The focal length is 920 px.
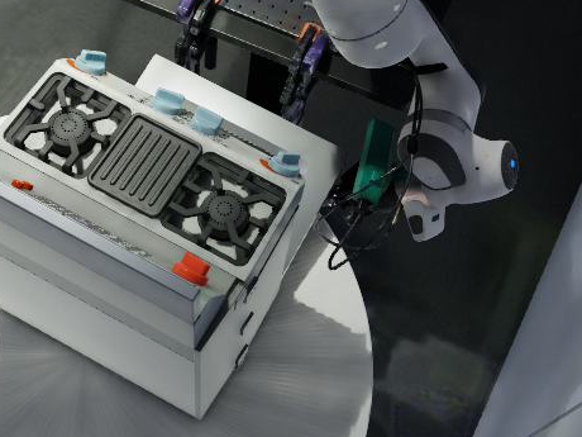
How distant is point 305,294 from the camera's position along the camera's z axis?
4.950ft

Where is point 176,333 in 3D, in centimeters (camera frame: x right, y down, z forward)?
(-13.2, 13.3, 106.4)

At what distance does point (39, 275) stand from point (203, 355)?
23.4cm

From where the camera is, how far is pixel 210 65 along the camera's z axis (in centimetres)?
178.0

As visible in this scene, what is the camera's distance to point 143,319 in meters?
1.085

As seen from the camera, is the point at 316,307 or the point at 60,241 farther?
the point at 316,307

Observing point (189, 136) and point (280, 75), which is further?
point (280, 75)

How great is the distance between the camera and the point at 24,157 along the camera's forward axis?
3.792 ft

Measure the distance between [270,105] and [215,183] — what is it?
805mm

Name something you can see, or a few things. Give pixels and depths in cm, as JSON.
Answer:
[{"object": "grey toy kitchen stove", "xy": [106, 256], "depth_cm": 95.4}]

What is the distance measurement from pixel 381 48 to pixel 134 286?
1.339 ft

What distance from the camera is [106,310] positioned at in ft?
3.737

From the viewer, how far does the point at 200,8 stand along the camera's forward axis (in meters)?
1.562

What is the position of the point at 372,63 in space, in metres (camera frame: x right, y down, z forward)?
(0.100, -0.189, 1.132)

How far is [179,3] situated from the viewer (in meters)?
1.612

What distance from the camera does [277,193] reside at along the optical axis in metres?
1.177

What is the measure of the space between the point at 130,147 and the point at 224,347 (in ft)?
0.962

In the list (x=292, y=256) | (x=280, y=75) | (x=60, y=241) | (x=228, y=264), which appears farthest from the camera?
(x=280, y=75)
